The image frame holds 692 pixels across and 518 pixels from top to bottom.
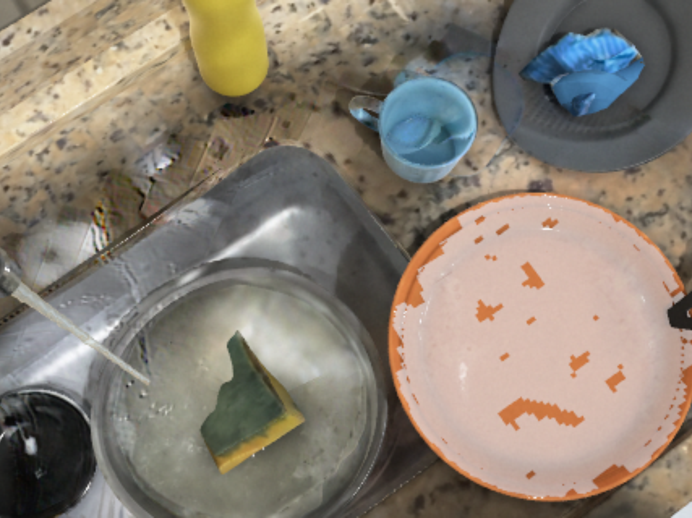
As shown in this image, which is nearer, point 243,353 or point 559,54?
point 559,54

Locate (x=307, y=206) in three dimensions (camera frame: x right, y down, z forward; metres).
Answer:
(-0.038, -0.052, 1.043)

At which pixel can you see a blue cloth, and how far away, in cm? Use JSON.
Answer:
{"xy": [593, 86], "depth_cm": 85.9}

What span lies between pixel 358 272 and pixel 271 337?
0.386ft

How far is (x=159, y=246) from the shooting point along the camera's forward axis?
0.972m

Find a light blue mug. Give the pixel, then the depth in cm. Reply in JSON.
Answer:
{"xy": [436, 115], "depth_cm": 89.4}

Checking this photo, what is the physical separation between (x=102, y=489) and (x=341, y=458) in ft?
0.749

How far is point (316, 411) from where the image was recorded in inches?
37.68

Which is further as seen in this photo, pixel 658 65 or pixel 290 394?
pixel 290 394

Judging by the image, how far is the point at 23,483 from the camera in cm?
97.8

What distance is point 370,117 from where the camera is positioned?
34.53 inches

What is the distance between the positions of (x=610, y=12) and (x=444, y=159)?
19.3 centimetres

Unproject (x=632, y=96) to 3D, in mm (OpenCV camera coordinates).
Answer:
(244, -139, 899)

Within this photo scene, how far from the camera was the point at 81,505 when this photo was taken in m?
0.978

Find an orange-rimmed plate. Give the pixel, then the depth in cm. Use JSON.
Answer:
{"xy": [483, 358], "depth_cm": 85.2}

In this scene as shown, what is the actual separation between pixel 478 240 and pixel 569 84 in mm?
148

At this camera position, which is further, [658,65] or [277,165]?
[277,165]

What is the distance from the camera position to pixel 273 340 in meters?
0.969

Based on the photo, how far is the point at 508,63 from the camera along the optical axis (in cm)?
90.3

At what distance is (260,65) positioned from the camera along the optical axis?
875 millimetres
